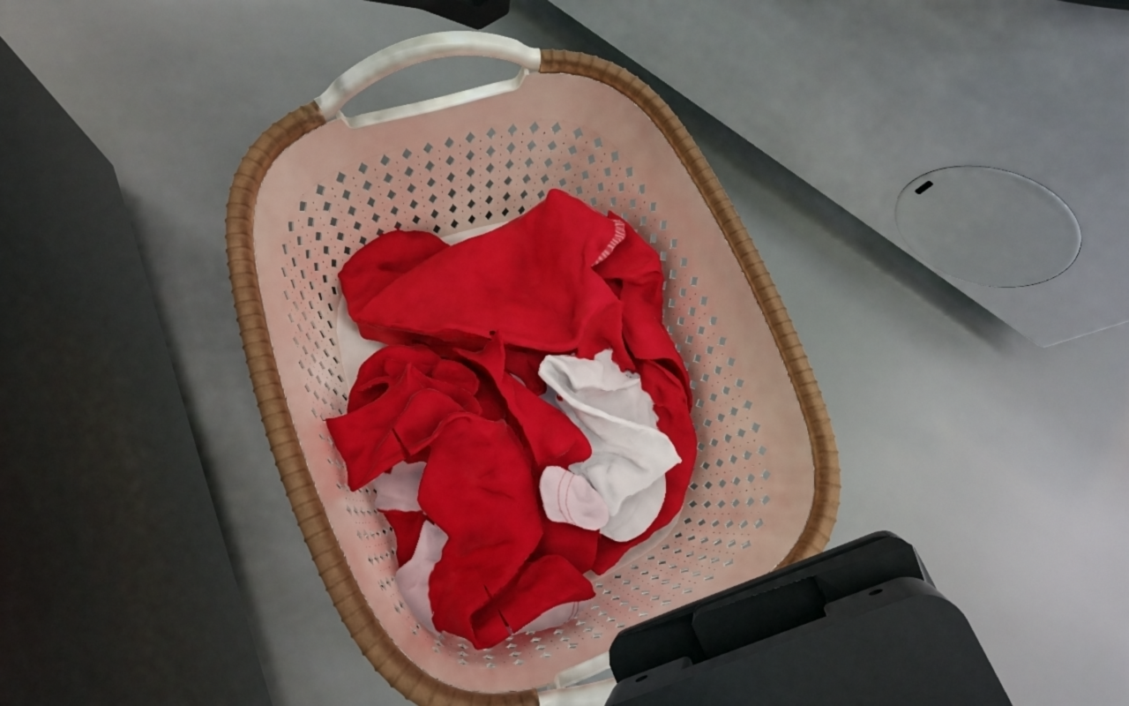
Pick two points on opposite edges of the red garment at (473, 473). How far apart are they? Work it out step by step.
Physical span ≈ 17.2 cm
Edge pixels: (410, 344), (548, 628)
Span in the image = sqrt((548 - 410)^2 + (628 - 344)^2) = 316 px
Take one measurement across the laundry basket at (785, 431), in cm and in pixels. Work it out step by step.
Physical span ≈ 24.1 cm
Edge pixels: (278, 472), (761, 258)
Span in the image = sqrt((761 - 278)^2 + (472 - 258)^2) = 528 px
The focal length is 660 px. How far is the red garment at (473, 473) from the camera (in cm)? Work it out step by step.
Distance = focal length * physical span / span in the image = 660 * 17.2 / 316 = 35.9 cm
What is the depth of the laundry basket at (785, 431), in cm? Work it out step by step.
Distance = focal length * physical span / span in the image = 660 * 24.1 / 528 = 30.1 cm
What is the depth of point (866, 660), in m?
0.11
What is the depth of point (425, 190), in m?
0.40
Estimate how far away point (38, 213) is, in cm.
27.8
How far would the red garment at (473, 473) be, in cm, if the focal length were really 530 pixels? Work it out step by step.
Distance = focal length * physical span / span in the image = 530 * 17.2 / 316 = 28.8 cm
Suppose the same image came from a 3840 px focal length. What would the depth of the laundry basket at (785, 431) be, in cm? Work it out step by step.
Distance = focal length * physical span / span in the image = 3840 * 24.1 / 528 = 175.3 cm
